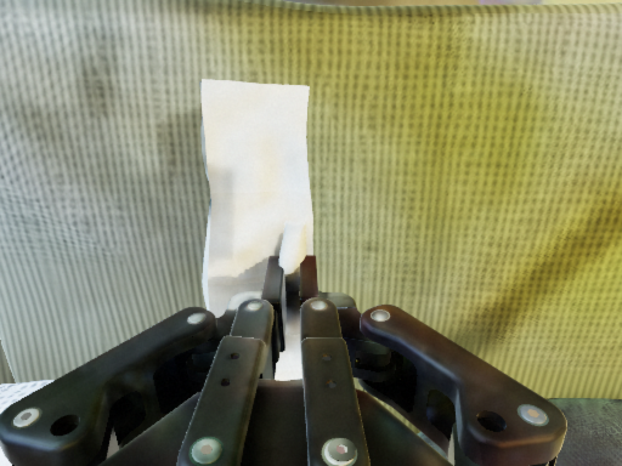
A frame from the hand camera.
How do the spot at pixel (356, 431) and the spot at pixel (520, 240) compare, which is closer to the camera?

The spot at pixel (356, 431)

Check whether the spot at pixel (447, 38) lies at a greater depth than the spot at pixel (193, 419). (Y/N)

Y

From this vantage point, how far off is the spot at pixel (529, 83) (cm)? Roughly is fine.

27cm

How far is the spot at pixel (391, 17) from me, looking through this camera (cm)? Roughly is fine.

26cm

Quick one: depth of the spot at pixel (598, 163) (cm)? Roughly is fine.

29cm

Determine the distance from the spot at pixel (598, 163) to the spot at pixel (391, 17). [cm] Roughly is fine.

17cm

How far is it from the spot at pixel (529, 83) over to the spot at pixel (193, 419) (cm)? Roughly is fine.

28cm

